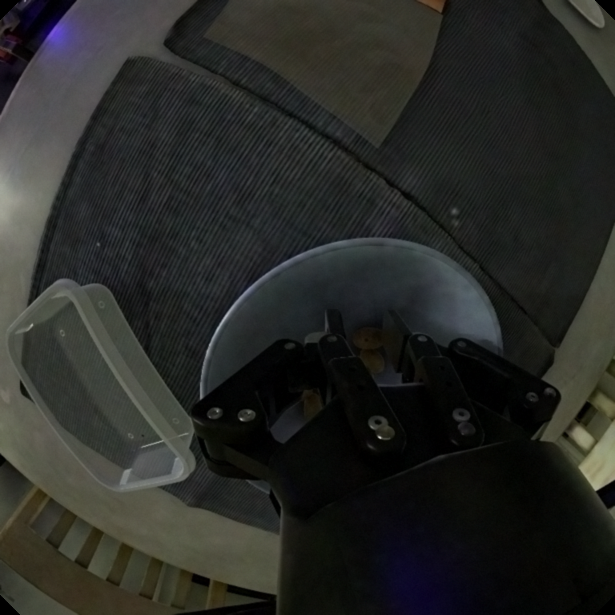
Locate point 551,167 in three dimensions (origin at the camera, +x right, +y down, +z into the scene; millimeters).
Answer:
(209, -120, 166)

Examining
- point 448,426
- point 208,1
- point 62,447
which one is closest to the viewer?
point 448,426

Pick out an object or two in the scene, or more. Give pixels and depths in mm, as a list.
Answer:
- clear container (137, 452): 205 mm

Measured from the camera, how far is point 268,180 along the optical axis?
0.533 ft

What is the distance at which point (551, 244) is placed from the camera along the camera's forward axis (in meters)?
0.184

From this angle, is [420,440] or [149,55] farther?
[149,55]

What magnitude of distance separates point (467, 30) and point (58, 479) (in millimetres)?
641

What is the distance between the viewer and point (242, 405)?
8.2 centimetres

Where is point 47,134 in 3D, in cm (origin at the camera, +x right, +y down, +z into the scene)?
(-20.8, -13.8, 13.5)

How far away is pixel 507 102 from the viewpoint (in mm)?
151

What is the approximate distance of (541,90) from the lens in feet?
0.476

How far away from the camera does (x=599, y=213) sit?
0.585 ft

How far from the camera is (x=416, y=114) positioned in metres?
0.154

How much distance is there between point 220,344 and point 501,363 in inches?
4.75

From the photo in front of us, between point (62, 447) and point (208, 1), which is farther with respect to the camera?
point (62, 447)

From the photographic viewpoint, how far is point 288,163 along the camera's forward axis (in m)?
0.160

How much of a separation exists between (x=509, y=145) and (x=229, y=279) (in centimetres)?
23.2

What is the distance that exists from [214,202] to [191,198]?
0.050ft
